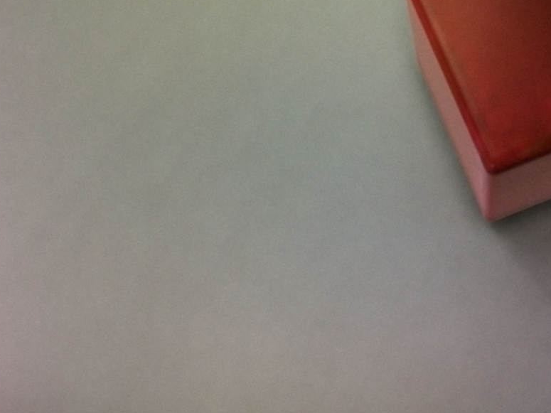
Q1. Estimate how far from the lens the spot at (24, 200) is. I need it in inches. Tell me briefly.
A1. It's 9.9 inches away.

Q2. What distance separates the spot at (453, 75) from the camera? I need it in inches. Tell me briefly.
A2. 7.1 inches, roughly.

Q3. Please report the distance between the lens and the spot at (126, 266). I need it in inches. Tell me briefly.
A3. That's 9.5 inches.

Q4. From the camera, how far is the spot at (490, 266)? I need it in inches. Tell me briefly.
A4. Somewhere near 8.6 inches.

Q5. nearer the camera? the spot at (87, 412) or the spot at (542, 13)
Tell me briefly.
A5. The spot at (542, 13) is nearer.

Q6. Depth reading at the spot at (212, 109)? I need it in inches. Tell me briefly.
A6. Estimated at 9.7 inches.

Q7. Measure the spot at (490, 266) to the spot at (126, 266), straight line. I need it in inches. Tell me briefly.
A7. ~3.8 inches

